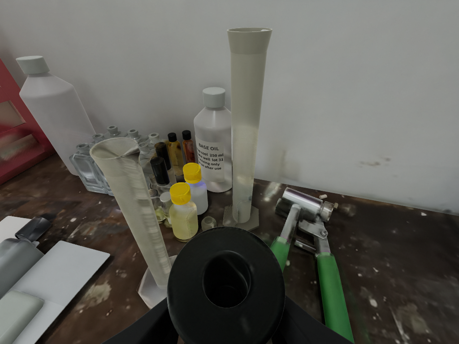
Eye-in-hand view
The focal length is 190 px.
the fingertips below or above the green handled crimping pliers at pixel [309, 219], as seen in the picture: below
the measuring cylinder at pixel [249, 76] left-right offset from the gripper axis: right 1.6 cm
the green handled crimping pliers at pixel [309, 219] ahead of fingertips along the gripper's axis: 14.2 cm
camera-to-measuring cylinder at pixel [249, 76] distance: 13.2 cm
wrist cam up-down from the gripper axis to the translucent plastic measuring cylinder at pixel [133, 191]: up 4.7 cm
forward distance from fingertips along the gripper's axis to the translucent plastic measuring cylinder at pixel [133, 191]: 2.3 cm
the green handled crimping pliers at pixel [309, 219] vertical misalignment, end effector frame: down 1.4 cm
